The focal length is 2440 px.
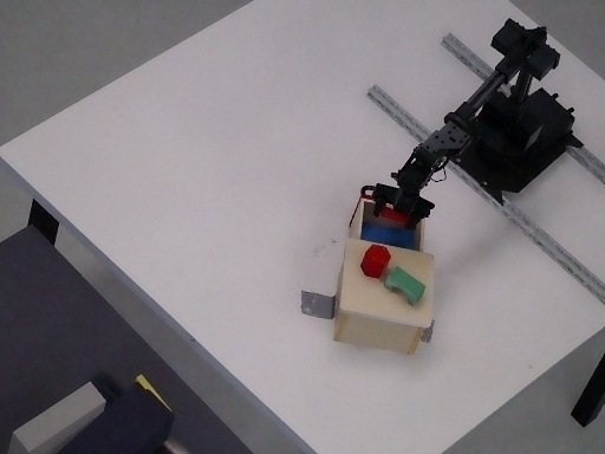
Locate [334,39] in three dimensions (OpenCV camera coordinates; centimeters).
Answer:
(5.9, -34.2, 445.2)

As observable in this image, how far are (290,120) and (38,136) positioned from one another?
1.490 ft

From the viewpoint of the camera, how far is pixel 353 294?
3981mm

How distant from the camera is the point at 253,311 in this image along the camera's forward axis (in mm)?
4049

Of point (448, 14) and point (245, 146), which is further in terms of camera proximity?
point (448, 14)

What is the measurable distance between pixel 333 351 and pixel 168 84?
0.60 metres

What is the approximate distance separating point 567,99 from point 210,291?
84.4 cm

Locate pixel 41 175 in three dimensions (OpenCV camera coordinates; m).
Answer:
(-0.440, -0.087, 4.123)

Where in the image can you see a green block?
(411, 290)

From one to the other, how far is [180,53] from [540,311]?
792mm

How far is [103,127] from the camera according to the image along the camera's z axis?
421.4 cm

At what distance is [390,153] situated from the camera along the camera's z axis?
4.32 metres

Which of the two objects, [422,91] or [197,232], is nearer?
[197,232]

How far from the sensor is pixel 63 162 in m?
4.15

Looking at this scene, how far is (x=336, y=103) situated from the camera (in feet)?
14.30

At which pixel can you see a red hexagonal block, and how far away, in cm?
[372, 266], 398.5 cm

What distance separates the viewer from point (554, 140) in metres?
4.37

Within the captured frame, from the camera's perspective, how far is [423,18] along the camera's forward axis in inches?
178.39
